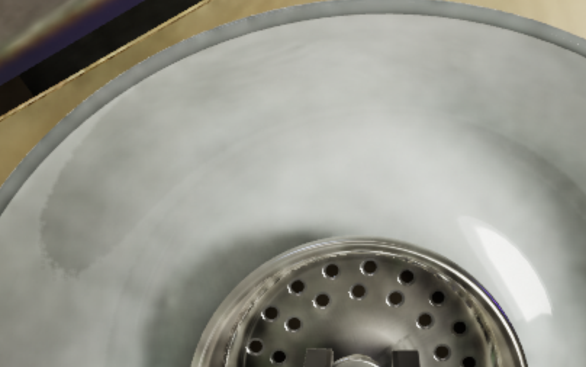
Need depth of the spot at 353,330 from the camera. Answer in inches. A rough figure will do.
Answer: Somewhere near 7 in.
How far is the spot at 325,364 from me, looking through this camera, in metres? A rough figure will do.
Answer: Roughly 0.17 m from the viewpoint.
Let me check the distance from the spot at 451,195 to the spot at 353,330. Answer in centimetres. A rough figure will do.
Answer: The distance is about 4 cm.
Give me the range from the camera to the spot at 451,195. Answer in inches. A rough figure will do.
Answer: I'd say 7 in.
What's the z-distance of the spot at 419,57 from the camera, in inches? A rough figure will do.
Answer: About 6 in.
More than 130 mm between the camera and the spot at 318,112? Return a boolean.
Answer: True
